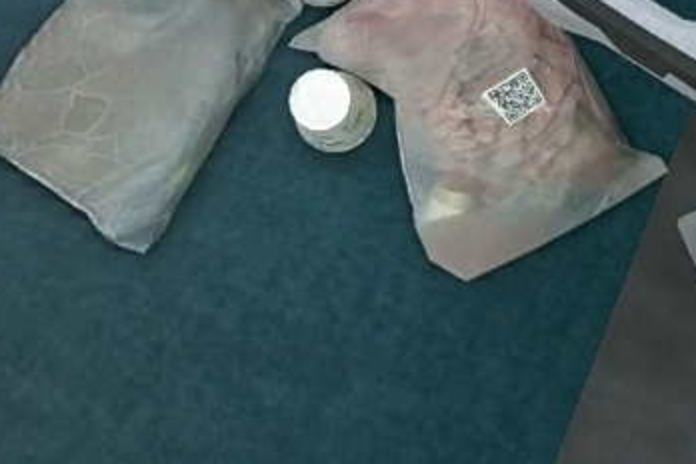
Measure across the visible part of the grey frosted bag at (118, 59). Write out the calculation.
Physical size ≈ 18.3 cm
Edge pixels: (50, 16), (223, 126)
Size in the image = √((223 - 50)² + (126 - 16)²) = 205 px
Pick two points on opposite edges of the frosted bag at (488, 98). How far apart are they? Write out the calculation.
Physical size ≈ 17.9 cm
Edge pixels: (400, 156), (573, 43)
Size in the image = √((573 - 400)² + (156 - 43)²) = 207 px
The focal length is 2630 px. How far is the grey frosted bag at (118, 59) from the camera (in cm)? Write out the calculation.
Distance from the camera = focal length · physical size / size in the image = 2630 · 18.3 / 205 = 234.8 cm
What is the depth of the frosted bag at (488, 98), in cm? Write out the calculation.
Distance from the camera = focal length · physical size / size in the image = 2630 · 17.9 / 207 = 227.4 cm
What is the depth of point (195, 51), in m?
2.281
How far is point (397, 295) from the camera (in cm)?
228.0
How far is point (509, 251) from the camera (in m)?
2.265
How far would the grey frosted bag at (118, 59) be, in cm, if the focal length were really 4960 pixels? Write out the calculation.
Distance from the camera = focal length · physical size / size in the image = 4960 · 18.3 / 205 = 442.8 cm
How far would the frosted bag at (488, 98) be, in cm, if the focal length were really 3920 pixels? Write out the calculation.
Distance from the camera = focal length · physical size / size in the image = 3920 · 17.9 / 207 = 339.0 cm
